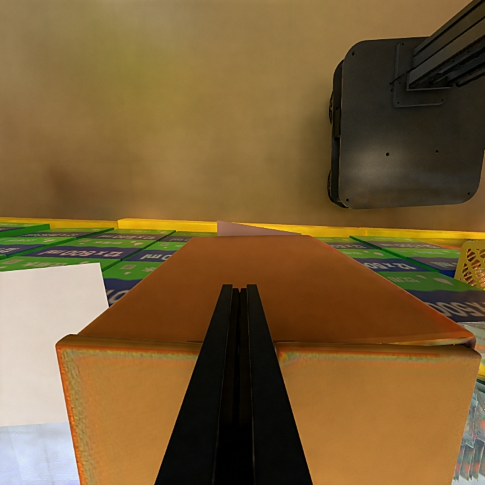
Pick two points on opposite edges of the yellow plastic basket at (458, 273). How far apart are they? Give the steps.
True span ≈ 10.6 cm
Edges: (469, 240), (469, 281)
Span in pixels = 281 - 240 = 41 px
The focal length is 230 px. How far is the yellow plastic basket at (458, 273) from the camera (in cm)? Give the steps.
Distance from the camera = focal length * true span / span in pixels = 230 * 10.6 / 41 = 59.5 cm
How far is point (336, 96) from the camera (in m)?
0.867
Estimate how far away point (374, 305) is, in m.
0.123
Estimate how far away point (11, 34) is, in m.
1.064
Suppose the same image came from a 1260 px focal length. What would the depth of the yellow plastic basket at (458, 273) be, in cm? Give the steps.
Distance from the camera = focal length * true span / span in pixels = 1260 * 10.6 / 41 = 325.8 cm
